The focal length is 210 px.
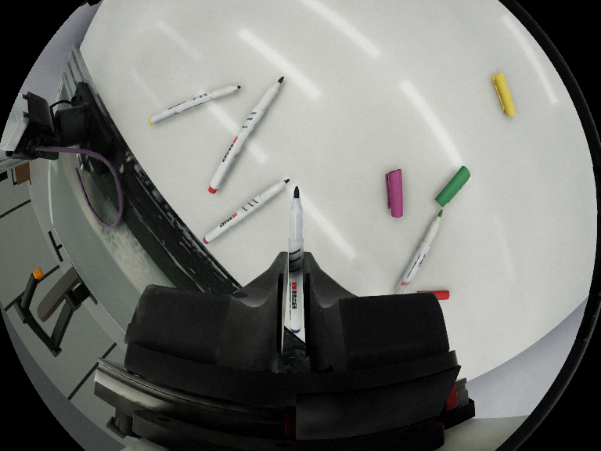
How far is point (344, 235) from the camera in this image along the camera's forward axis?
0.674 ft

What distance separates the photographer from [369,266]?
21.3cm

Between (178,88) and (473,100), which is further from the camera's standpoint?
(178,88)

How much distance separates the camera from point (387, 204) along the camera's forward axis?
178mm

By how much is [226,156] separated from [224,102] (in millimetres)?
56

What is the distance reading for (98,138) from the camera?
20.2cm

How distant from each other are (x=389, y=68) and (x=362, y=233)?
0.503 feet

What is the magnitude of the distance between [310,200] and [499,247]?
221 millimetres

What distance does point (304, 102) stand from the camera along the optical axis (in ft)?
0.535

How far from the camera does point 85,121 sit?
18.3cm

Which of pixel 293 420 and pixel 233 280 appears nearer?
pixel 293 420

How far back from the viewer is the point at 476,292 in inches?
7.62

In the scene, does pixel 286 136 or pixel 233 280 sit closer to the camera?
pixel 286 136

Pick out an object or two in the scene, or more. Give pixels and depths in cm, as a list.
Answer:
- purple pen cap (397, 185): 16.3 cm
- yellow pen cap (504, 92): 10.1 cm
- green pen cap (464, 174): 14.2 cm

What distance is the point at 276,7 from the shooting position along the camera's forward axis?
125mm

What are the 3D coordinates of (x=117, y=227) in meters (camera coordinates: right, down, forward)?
(-0.324, 0.003, 0.284)

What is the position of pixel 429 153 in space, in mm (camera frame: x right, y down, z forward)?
(111, -62, 155)
